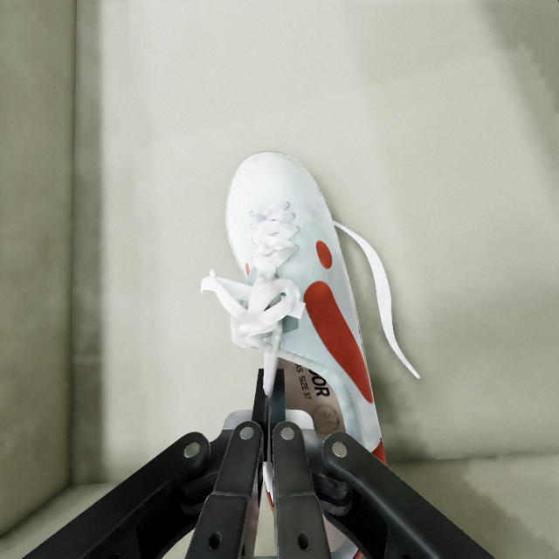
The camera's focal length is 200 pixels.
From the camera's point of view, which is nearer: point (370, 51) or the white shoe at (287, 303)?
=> The white shoe at (287, 303)
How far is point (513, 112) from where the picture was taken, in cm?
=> Approximately 17.3 cm
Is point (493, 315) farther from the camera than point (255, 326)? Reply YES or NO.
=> YES
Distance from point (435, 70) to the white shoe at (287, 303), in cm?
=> Approximately 27.3 cm
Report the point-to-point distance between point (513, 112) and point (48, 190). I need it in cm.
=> Approximately 43.9 cm
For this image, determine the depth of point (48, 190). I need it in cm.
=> Approximately 19.9 cm
